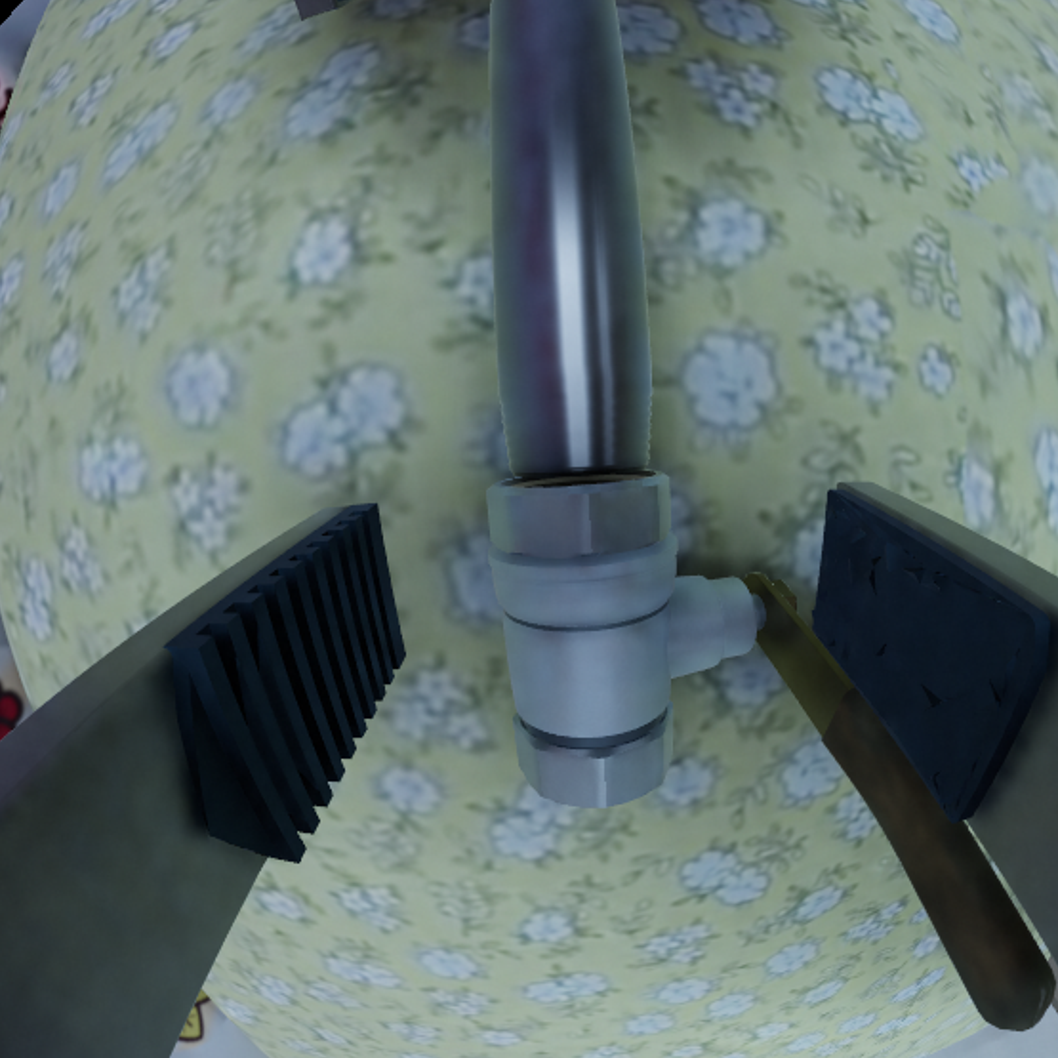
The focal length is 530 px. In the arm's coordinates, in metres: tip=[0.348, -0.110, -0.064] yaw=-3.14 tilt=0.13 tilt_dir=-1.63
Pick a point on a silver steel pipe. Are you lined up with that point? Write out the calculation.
Silver steel pipe: at (540, 20)
Spot straight below the gripper: (598, 543)
Error right in the picture: about -0.006 m
Error up in the picture: about 0.115 m
Picture right, in the arm's axes = (cos(yaw), sin(yaw)) = (cos(-3.14), sin(-3.14)) = (-1.000, -0.002)
Picture up, in the arm's axes = (-sin(yaw), cos(yaw)) = (0.002, -1.000)
Move = error right * picture right + error up * picture up = -0.006 * (-1.000, -0.002) + 0.115 * (0.002, -1.000) = (0.006, -0.115) m
New position = tip + move = (0.348, -0.110) + (0.006, -0.115) = (0.354, -0.225) m
Distance to move = sqrt(0.006^2 + (-0.115)^2) = 0.115 m
Lined up (within 0.02 m)? 0.115 >= 0.02, so no
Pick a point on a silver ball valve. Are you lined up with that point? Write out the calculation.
Silver ball valve: at (578, 633)
Spot straight below the gripper: (598, 543)
Error right in the picture: about -0.004 m
Error up in the picture: about -0.017 m
Picture right, in the arm's axes = (cos(yaw), sin(yaw)) = (cos(-3.14), sin(-3.14)) = (-1.000, -0.002)
Picture up, in the arm's axes = (-sin(yaw), cos(yaw)) = (0.002, -1.000)
Move = error right * picture right + error up * picture up = -0.004 * (-1.000, -0.002) + (-0.017) * (0.002, -1.000) = (0.004, 0.017) m
New position = tip + move = (0.348, -0.110) + (0.004, 0.017) = (0.352, -0.093) m
Distance to move = sqrt(0.004^2 + 0.017^2) = 0.017 m
Lined up (within 0.02 m)? 0.017 < 0.02, so yes
